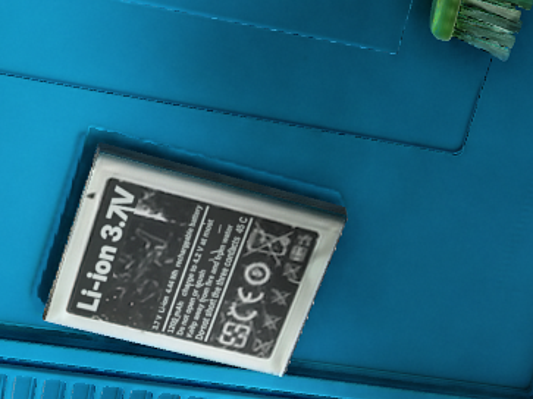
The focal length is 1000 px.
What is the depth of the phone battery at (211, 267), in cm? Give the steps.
Actual size: about 5.5 cm
Edge pixels: (70, 231), (317, 295)
Apparent size = sqrt((317 - 70)^2 + (295 - 231)^2) = 255 px
Distance from the camera = focal length * actual size / apparent size = 1000 * 5.5 / 255 = 21.6 cm
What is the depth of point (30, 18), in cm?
19.8
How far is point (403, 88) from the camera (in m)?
0.214
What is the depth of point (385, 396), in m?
0.238
